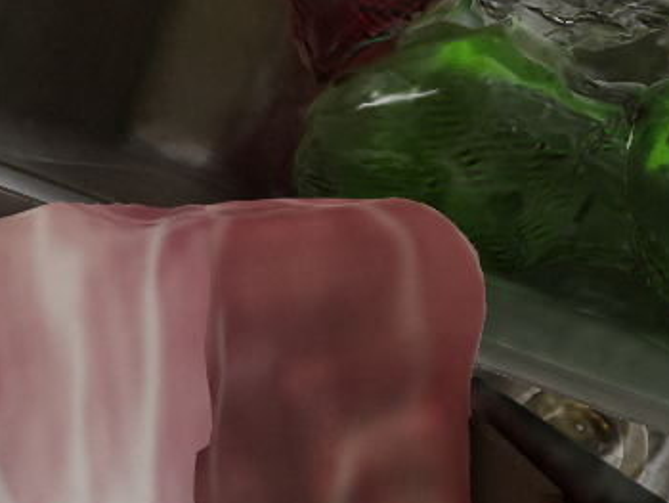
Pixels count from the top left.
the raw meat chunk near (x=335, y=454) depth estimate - 13.0 cm
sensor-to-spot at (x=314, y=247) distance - 12.8 cm
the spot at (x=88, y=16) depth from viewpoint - 42.7 cm
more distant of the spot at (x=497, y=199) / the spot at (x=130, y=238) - the spot at (x=497, y=199)
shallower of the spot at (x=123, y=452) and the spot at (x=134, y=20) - the spot at (x=123, y=452)
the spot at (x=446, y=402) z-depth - 13.3 cm
